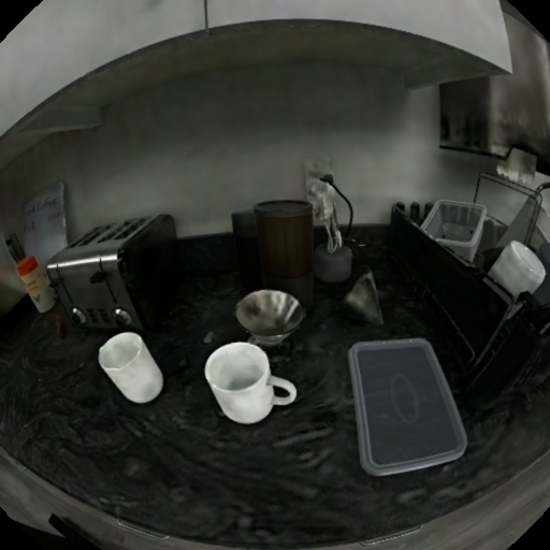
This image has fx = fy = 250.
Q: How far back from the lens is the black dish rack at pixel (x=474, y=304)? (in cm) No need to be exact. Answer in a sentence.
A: The black dish rack at pixel (x=474, y=304) sits 27 cm from the camera.
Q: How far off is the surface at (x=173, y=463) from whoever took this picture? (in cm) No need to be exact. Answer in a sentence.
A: The distance between the lens and the surface at (x=173, y=463) is 23 cm.
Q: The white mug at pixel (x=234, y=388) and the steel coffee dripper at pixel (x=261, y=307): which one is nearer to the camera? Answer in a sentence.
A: Of the white mug at pixel (x=234, y=388) and the steel coffee dripper at pixel (x=261, y=307), the shallower in depth is the white mug.
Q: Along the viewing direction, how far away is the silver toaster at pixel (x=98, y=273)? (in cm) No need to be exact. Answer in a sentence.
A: From the lens, the silver toaster at pixel (x=98, y=273) is about 37 cm away.
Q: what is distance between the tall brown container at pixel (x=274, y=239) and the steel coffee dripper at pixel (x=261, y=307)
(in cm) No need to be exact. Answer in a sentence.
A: The Euclidean distance from the tall brown container at pixel (x=274, y=239) to the steel coffee dripper at pixel (x=261, y=307) measures 11 cm.
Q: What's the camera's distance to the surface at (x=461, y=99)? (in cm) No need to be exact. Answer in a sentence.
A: The photo places the surface at (x=461, y=99) at a depth of 34 cm.
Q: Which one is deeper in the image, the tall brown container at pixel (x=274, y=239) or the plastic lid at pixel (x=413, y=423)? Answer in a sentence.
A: Between the tall brown container at pixel (x=274, y=239) and the plastic lid at pixel (x=413, y=423), the one that lies farther from the camera is the tall brown container.
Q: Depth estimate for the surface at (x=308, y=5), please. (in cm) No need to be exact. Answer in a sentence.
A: Along the camera's viewing axis, the surface at (x=308, y=5) is 14 cm out.
